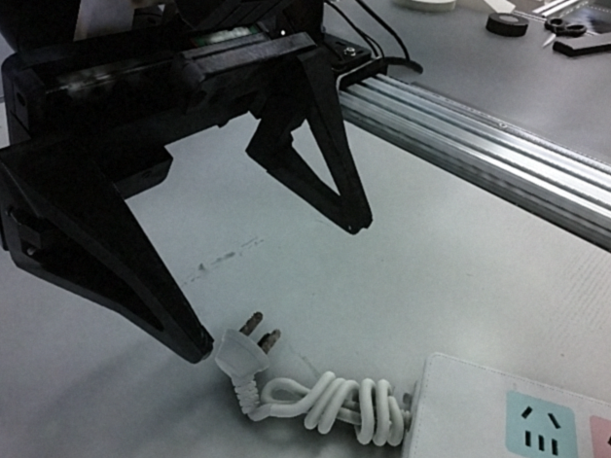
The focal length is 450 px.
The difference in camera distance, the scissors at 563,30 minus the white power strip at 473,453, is 52.8 centimeters.
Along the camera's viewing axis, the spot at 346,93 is 53.8 centimeters out.
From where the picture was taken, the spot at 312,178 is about 22.6 centimeters away.
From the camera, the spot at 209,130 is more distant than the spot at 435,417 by 26.7 centimeters.
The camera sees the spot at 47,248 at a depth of 16.0 centimeters.
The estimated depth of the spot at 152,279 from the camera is 13.7 centimeters.
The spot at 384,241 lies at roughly 36.4 centimeters from the camera.
